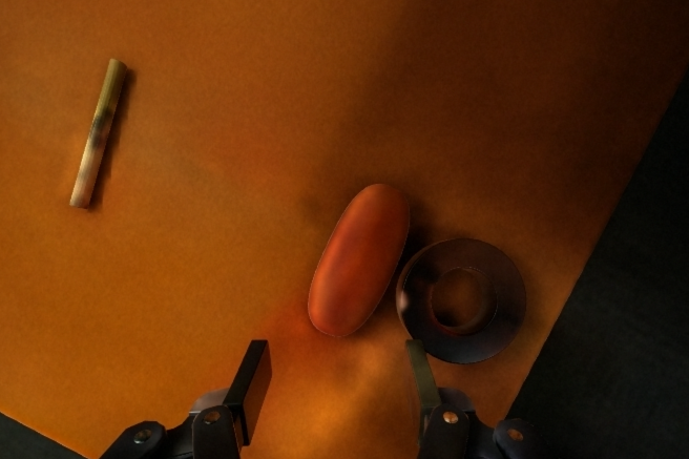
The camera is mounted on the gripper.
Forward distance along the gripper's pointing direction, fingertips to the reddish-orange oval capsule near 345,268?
The reddish-orange oval capsule near 345,268 is 0.024 m ahead.
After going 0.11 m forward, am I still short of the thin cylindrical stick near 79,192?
no
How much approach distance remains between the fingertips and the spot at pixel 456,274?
The spot at pixel 456,274 is 0.043 m ahead.
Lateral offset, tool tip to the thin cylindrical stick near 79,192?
That's 0.143 m left.
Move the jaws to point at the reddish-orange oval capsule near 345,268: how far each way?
0.003 m right and 0.031 m up.
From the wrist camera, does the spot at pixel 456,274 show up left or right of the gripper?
My answer: right.
